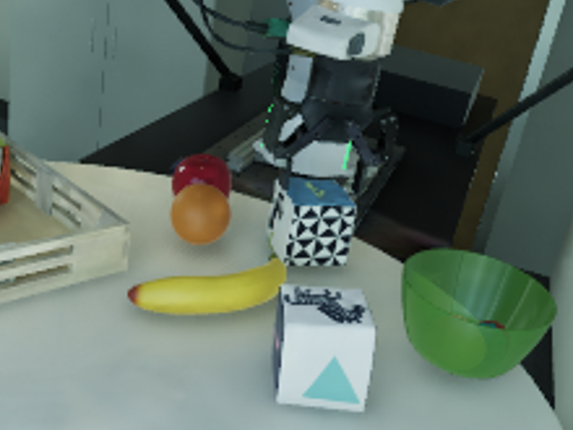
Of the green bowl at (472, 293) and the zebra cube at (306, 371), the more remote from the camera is the green bowl.
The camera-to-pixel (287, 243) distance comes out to 34.6 in.
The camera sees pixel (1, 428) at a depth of 22.8 in.
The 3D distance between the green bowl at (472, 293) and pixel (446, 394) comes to 5.5 in.
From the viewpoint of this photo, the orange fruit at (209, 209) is 34.1 in away.
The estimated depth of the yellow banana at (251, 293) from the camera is 30.4 in.
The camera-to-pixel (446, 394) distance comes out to 28.2 in.
